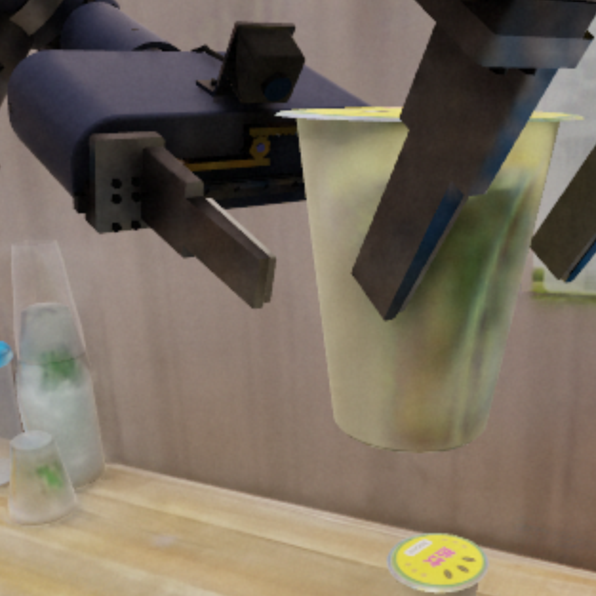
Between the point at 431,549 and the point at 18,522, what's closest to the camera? The point at 431,549
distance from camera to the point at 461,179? About 0.174 metres
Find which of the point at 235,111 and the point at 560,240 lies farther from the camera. The point at 235,111
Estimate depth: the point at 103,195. About 0.300 metres
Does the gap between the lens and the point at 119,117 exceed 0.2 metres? Yes
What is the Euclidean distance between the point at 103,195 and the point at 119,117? About 0.031 metres
